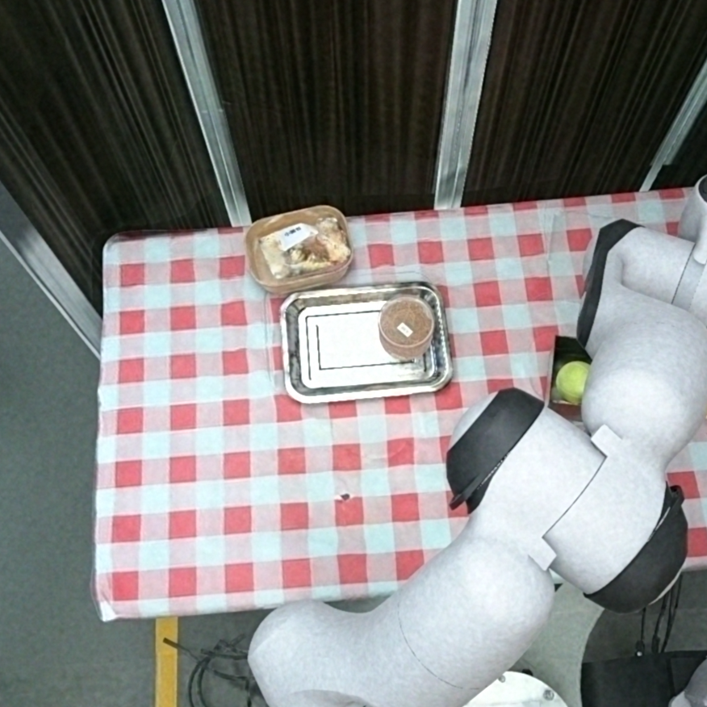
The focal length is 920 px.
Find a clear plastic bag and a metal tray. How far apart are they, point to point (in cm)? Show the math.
Clear plastic bag: at (331, 255), depth ≈ 143.4 cm
Metal tray: at (318, 332), depth ≈ 143.9 cm
Gap in the image plane ≈ 12.2 cm
Depth gap = 143.9 - 143.4 = 0.5 cm
Straight-line distance = √(gap in the image plane² + depth gap²) = √(12.2² + 0.5²) = 12.2 cm
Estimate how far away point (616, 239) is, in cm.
105.1
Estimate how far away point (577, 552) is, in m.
0.74
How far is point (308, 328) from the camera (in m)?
1.44
